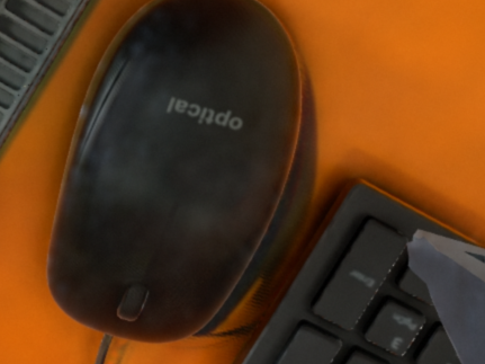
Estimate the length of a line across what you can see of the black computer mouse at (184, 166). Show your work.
Actual size ≈ 5.9 cm
Edges: (74, 129), (280, 198)
Apparent size = √((280 − 74)² + (198 − 129)²) = 217 px
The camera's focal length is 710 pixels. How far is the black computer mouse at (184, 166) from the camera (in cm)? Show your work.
Depth = focal length × actual size ÷ apparent size = 710 × 5.9 ÷ 217 = 19.3 cm
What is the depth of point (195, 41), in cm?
18.8
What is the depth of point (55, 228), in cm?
20.4
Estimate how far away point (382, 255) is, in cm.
21.0
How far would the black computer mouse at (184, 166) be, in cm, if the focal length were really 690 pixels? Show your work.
Depth = focal length × actual size ÷ apparent size = 690 × 5.9 ÷ 217 = 18.8 cm
